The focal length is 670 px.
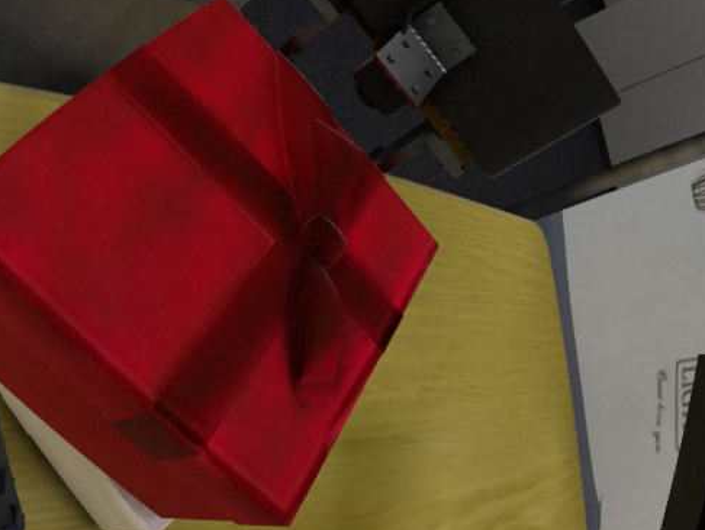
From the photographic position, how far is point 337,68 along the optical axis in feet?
5.796

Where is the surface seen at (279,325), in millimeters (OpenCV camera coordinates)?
(-26, 21, 235)

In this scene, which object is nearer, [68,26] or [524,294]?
[68,26]

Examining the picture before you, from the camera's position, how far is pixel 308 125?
272 millimetres

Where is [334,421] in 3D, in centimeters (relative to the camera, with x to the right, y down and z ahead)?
(-0.7, 5.7, 23.9)

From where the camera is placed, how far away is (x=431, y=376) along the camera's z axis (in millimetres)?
554

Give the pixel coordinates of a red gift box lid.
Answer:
[242, 347]

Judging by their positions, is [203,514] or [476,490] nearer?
[203,514]

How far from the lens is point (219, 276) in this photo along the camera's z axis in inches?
8.85

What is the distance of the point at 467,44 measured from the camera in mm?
279

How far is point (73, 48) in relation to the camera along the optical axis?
0.407 meters

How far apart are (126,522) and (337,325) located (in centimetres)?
15.9

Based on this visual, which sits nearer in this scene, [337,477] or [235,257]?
[235,257]

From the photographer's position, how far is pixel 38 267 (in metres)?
0.183

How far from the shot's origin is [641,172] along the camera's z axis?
28.46 inches

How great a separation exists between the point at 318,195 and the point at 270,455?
10.4cm

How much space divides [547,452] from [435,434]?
0.174 metres

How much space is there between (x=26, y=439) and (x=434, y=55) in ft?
0.933
